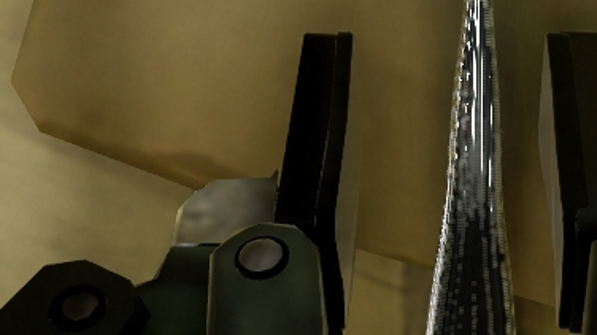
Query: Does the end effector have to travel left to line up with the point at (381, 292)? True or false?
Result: True.
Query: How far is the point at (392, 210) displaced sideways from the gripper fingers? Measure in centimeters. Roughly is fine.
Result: Left by 1 centimeter.
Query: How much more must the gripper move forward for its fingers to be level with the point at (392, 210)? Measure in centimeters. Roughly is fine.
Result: 1 centimeter.
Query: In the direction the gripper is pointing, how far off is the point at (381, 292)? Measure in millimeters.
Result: 6 millimeters.
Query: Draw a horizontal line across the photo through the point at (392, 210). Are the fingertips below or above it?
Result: In the photo, the fingertips are above the point at (392, 210).
